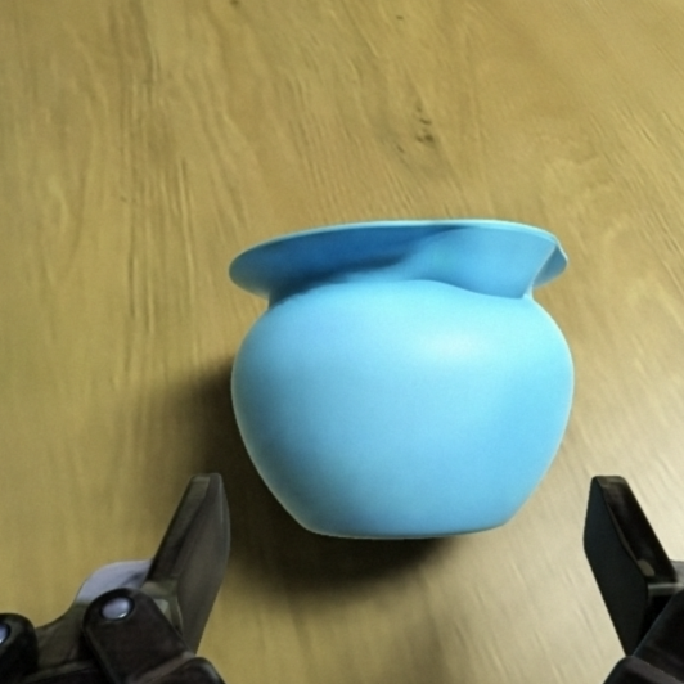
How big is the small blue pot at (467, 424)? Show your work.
Physical size ≈ 9.0 cm
Edge pixels: (231, 383), (573, 376)
Size in pixels = √((573 - 231)² + (383 - 376)²) = 342 px
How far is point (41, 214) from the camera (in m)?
0.29
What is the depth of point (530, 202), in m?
0.30
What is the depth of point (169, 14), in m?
0.35
